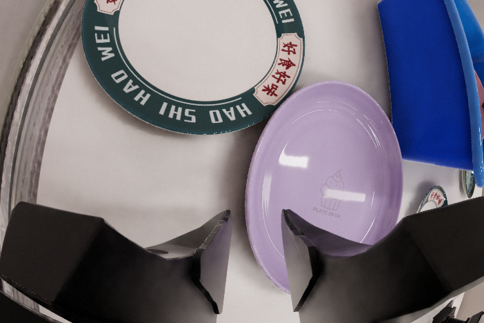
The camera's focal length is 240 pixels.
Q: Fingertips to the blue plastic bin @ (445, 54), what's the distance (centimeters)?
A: approx 25.7 centimeters
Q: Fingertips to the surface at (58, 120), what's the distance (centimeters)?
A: approx 14.2 centimeters
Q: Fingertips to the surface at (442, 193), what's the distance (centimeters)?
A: approx 39.6 centimeters
